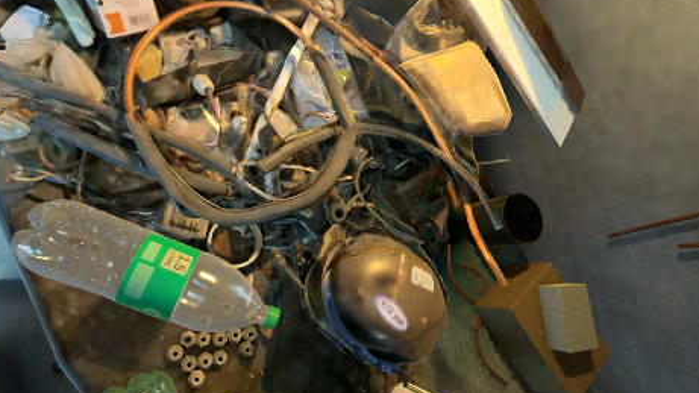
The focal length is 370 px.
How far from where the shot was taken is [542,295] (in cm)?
72.6

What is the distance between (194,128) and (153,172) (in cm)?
12.0

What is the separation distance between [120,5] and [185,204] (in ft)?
1.033

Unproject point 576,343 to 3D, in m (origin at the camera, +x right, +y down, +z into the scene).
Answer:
(0.388, 0.251, 0.688)

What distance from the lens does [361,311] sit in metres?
0.478

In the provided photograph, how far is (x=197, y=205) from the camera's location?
49.4 cm

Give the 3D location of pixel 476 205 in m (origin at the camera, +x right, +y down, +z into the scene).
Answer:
(0.258, 0.015, 0.794)

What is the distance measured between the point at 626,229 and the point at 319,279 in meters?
0.635

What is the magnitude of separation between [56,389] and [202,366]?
61.8cm

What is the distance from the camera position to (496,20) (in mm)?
552

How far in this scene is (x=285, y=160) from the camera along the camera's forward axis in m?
0.554

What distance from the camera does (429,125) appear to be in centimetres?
54.3

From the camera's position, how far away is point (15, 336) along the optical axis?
841mm

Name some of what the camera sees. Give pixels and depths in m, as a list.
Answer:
- black compressor (370, 284): 0.484 m
- clear bottle (149, 270): 0.457 m
- brown box (514, 330): 0.725 m

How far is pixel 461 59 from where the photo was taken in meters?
0.557

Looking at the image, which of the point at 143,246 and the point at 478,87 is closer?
the point at 143,246

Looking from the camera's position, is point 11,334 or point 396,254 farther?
point 11,334

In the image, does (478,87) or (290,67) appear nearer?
(478,87)
